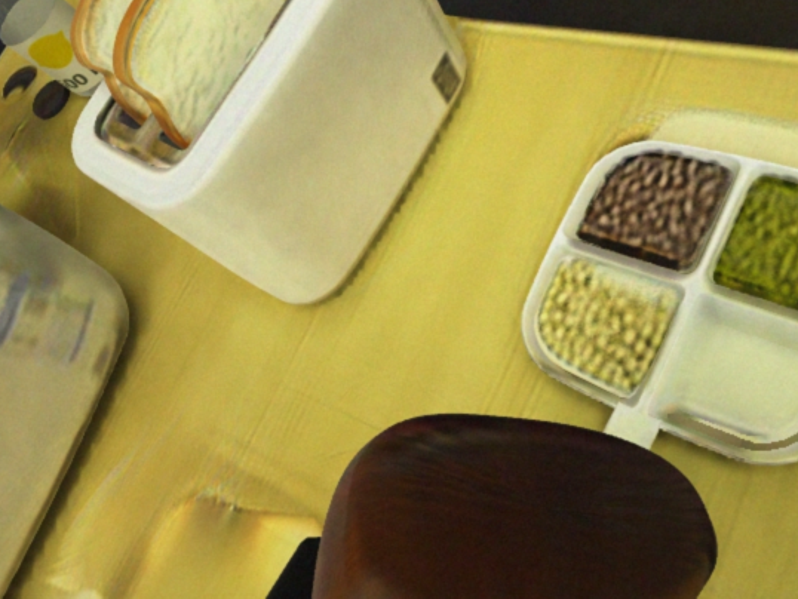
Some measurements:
claw alignment to the white toaster at [393, 68] - Right by 1.6 centimetres / up by 3.6 centimetres
sideways move to the red beans at [672, 194] - Right by 17.0 centimetres
the soybeans at [589, 309] fingertip range - 29.7 centimetres
Euclidean distance to the white divided dish at [702, 386] from fingertips - 29.8 centimetres
remaining TCP advance to the white toaster at [393, 68] - 34.5 centimetres
the red beans at [672, 194] forward separation from the fingertips along the gripper's pointing direction - 29.0 centimetres
